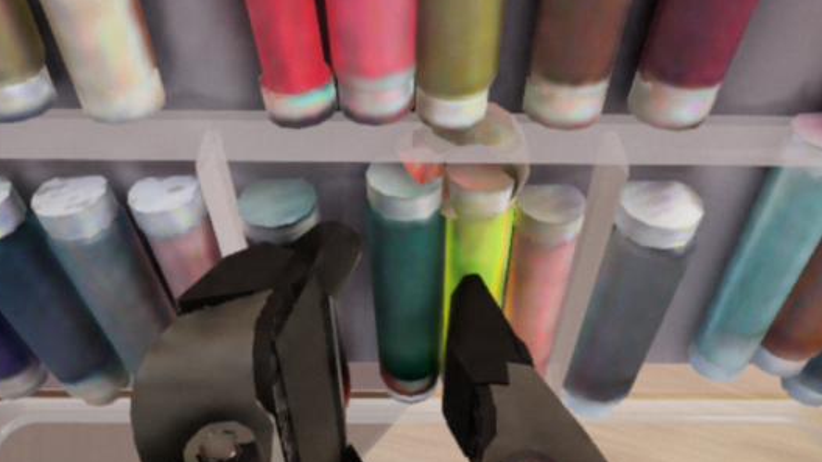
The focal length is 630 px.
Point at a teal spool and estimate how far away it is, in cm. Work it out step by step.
Location: (749, 308)
Edges: (736, 244), (796, 280)
Size in pixels = √((796 - 736)² + (280 - 244)²) = 70 px
Real size ≈ 1.4 cm
Depth = focal length · real size / size in pixels = 630 · 1.4 / 70 = 12.6 cm
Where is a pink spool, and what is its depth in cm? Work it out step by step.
Location: (369, 39)
Edges: (331, 55), (415, 55)
Size in pixels = 415 - 331 = 84 px
Real size ≈ 1.3 cm
Depth = focal length · real size / size in pixels = 630 · 1.3 / 84 = 9.8 cm
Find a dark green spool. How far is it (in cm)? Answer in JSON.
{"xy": [402, 201], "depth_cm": 11.0}
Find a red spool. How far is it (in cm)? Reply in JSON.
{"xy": [295, 66], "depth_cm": 9.5}
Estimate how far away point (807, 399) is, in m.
0.163
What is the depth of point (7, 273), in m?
0.123
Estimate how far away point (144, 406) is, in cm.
8.6
